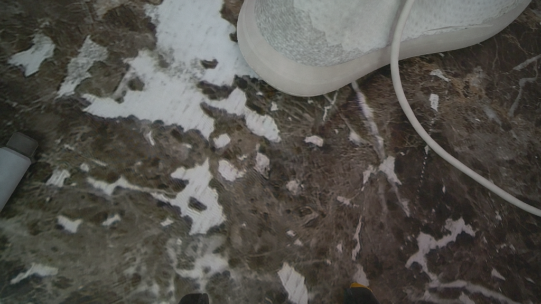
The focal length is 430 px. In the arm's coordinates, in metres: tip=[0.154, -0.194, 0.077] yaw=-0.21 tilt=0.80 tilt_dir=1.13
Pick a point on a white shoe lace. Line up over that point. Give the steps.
White shoe lace: pixel (505, 196)
Going straight down, the gripper lands at: (217, 280)
Gap right in the image ≈ 0.179 m
Gap up in the image ≈ 0.042 m
Image right, in the arm's axes = (cos(yaw), sin(yaw)) = (cos(-0.21), sin(-0.21)) = (0.978, -0.208)
Image up, in the arm's axes = (-sin(yaw), cos(yaw)) = (0.208, 0.978)
Move = gap right × image right + gap up × image up = 0.179 × (0.978, -0.208) + 0.042 × (0.208, 0.978) = (0.184, 0.004) m
Goal = tip + move = (0.154, -0.194) + (0.184, 0.004) = (0.338, -0.190) m
Length of the move = √(0.184² + 0.004²) = 0.184 m
Lined up before the move (within 0.02 m)? 0.184 ≥ 0.02, so no
